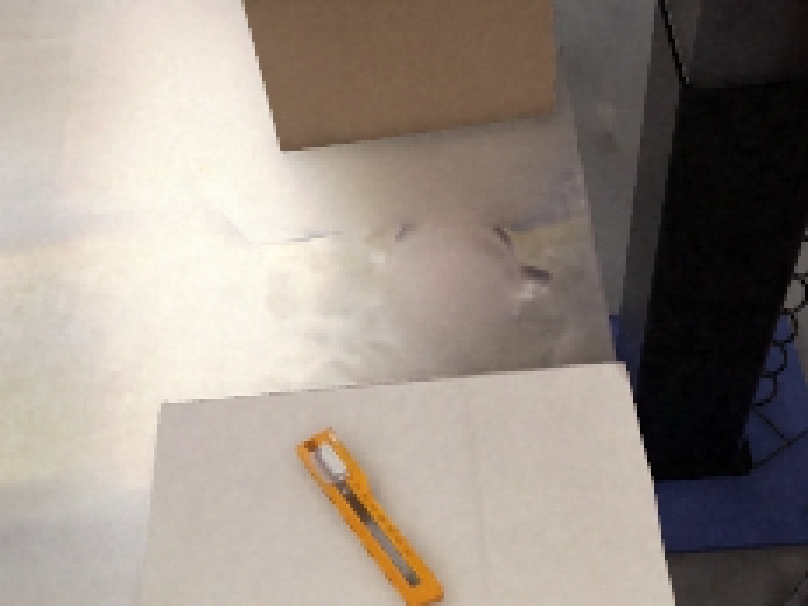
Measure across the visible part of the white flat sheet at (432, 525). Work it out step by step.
True size ≈ 36.4 cm
Opposite edges: (147, 546), (657, 509)
Apparent size = √((657 − 147)² + (546 − 509)²) = 511 px
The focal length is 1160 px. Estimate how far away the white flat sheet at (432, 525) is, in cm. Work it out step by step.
Distance from the camera = focal length × true size / apparent size = 1160 × 36.4 / 511 = 82.6 cm
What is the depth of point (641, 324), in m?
1.467
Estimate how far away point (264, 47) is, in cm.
95.7
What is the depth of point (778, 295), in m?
1.377
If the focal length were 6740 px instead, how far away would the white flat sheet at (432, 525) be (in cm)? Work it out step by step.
Distance from the camera = focal length × true size / apparent size = 6740 × 36.4 / 511 = 480.1 cm
